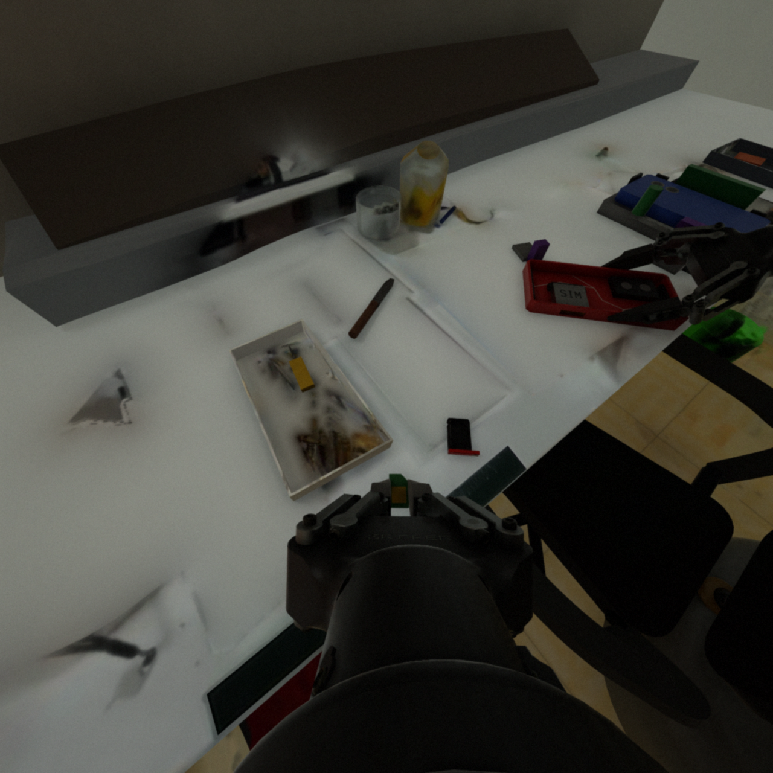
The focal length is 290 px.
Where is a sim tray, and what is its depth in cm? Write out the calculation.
Position in the image: (455, 439)
Opposite edges: (463, 418), (463, 455)
Span in pixels = 455 − 418 = 37 px
True span ≈ 3.6 cm
Distance = focal length × true span ÷ span in pixels = 290 × 3.6 ÷ 37 = 28.2 cm
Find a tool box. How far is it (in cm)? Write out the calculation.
Position in the image: (317, 455)
Opposite edges: (260, 426), (346, 378)
Span in pixels = √((346 − 260)² + (426 − 378)²) = 98 px
True span ≈ 9.0 cm
Distance = focal length × true span ÷ span in pixels = 290 × 9.0 ÷ 98 = 26.6 cm
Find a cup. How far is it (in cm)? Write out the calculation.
Position in the image: (378, 224)
Opposite edges: (378, 185), (378, 238)
Span in pixels = 238 − 185 = 53 px
True span ≈ 8.1 cm
Distance = focal length × true span ÷ span in pixels = 290 × 8.1 ÷ 53 = 44.3 cm
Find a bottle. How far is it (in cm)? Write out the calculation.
Position in the image: (423, 191)
Opposite edges: (399, 187), (444, 188)
Span in pixels = √((444 − 399)² + (188 − 187)²) = 45 px
True span ≈ 6.4 cm
Distance = focal length × true span ÷ span in pixels = 290 × 6.4 ÷ 45 = 41.2 cm
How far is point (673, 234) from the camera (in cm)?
33.5
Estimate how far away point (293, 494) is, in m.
0.222
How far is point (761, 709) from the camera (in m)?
0.354
